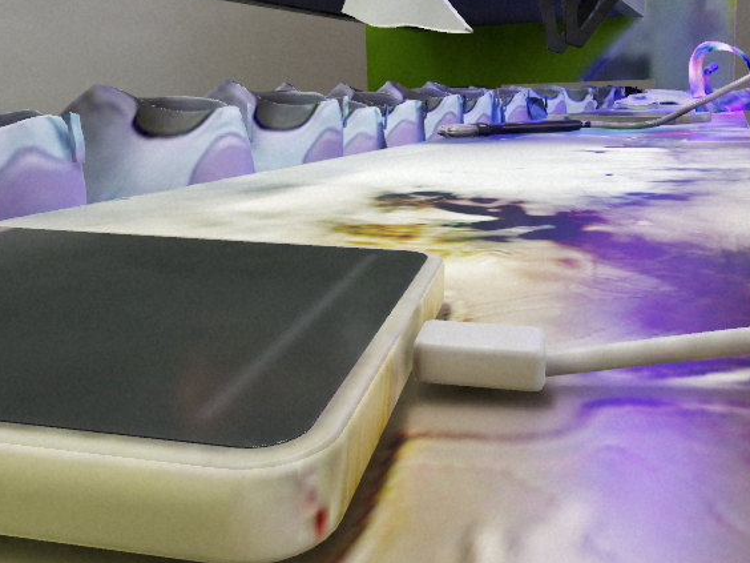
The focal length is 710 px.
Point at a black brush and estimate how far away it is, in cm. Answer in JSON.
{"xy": [459, 128], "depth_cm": 58.1}
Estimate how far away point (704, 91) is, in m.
0.93
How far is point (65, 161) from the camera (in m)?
0.36
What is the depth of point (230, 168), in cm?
46.9
